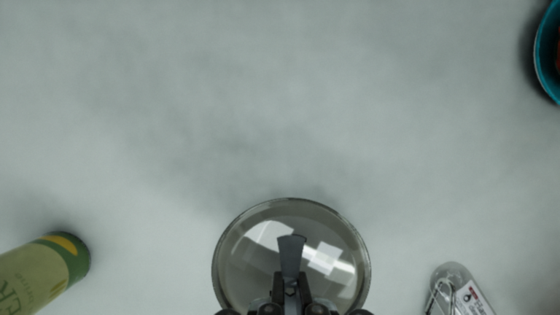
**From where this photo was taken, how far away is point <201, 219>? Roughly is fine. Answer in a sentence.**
Point <201, 219> is at a depth of 17 cm.

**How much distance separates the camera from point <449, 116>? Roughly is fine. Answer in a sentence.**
From the viewpoint of this photo, point <449, 116> is 17 cm away.

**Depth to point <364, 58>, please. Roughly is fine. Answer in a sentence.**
The picture puts point <364, 58> at a depth of 16 cm.

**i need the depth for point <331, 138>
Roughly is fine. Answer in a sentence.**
The distance between the camera and point <331, 138> comes out to 16 cm.

